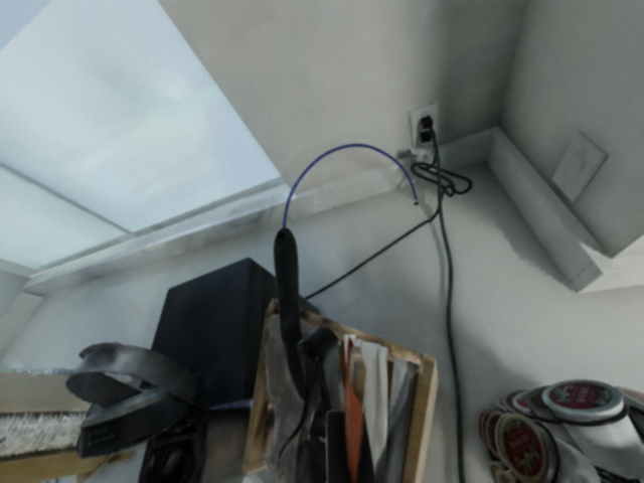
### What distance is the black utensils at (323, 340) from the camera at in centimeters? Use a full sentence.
The estimated depth of the black utensils at (323, 340) from the camera is 18.0 cm.

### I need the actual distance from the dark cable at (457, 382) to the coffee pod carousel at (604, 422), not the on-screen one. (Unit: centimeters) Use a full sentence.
The dark cable at (457, 382) and the coffee pod carousel at (604, 422) sit about 31.8 cm from each other.

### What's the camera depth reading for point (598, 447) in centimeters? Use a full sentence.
By my estimate, point (598, 447) is 17.3 cm from the camera.

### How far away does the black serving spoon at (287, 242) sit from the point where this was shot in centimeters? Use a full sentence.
Along the camera's viewing axis, the black serving spoon at (287, 242) is 24.3 cm out.

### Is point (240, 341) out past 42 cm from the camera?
No.

